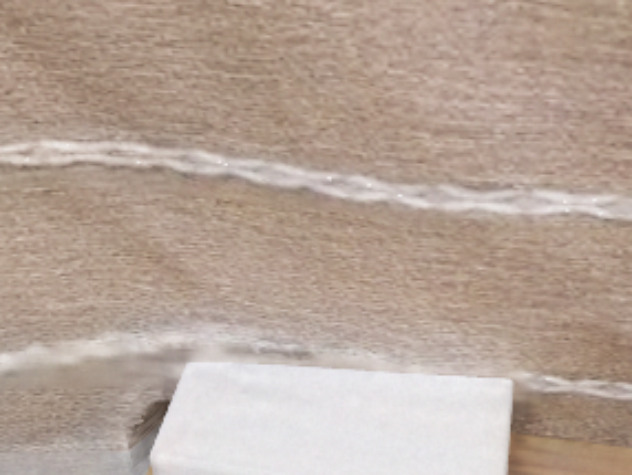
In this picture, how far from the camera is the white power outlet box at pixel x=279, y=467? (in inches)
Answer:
About 16.2 inches.
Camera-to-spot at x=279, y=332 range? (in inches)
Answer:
About 17.2 inches.
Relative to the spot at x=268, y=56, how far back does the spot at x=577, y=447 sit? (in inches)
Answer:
About 5.2 inches.
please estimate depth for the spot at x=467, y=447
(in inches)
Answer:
About 16.3 inches.
